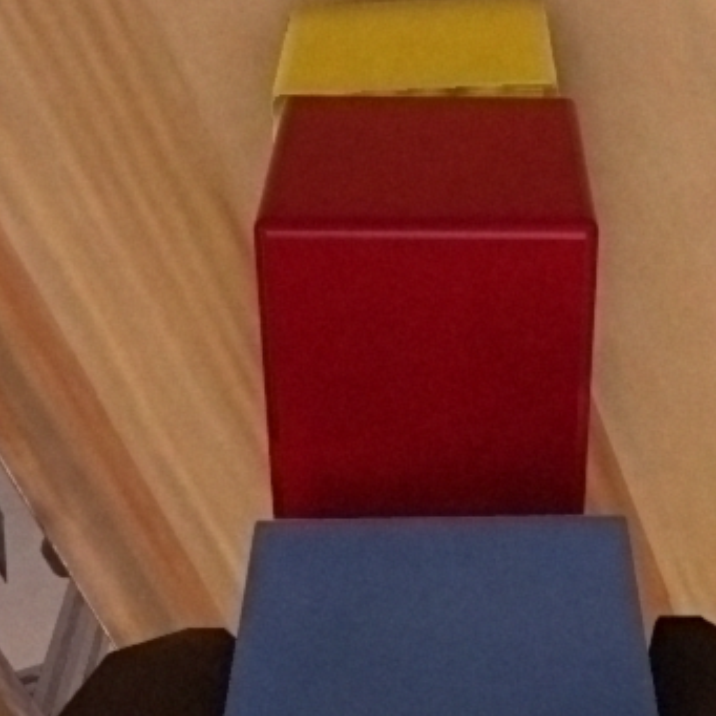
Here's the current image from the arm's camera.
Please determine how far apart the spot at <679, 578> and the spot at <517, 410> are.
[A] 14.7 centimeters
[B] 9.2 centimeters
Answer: [B] 9.2 centimeters
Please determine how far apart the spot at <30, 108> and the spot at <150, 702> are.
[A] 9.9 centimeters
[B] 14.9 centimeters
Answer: [A] 9.9 centimeters
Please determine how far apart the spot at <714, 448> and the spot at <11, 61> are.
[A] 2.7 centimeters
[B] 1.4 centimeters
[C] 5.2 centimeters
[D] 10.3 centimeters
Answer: [D] 10.3 centimeters
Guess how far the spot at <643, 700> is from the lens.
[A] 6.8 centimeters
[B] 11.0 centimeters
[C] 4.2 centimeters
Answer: [B] 11.0 centimeters
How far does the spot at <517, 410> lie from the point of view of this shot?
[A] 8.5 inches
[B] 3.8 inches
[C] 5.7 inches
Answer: [C] 5.7 inches
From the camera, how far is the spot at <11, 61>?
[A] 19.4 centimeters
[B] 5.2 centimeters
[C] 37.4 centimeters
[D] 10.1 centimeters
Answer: [A] 19.4 centimeters
